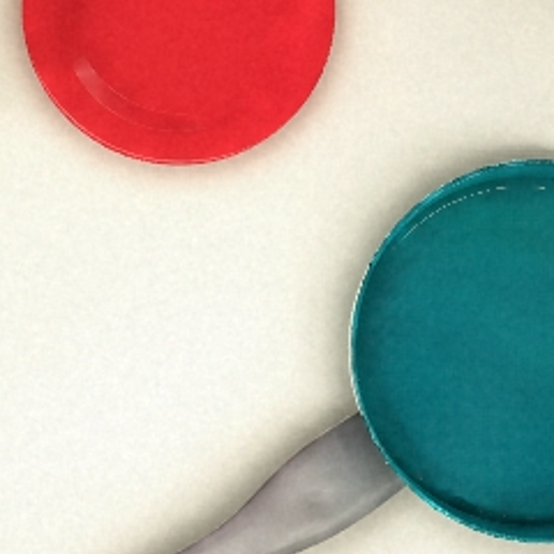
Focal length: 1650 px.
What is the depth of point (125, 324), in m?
0.510
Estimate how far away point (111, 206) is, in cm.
51.1
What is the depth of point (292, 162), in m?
0.513
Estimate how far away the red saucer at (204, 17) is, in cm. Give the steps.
True span ≈ 9.6 cm
Edges: (23, 10), (334, 10)
Span in the image = 334 − 23 = 311 px
Depth = focal length × true span ÷ span in the image = 1650 × 9.6 ÷ 311 = 50.9 cm
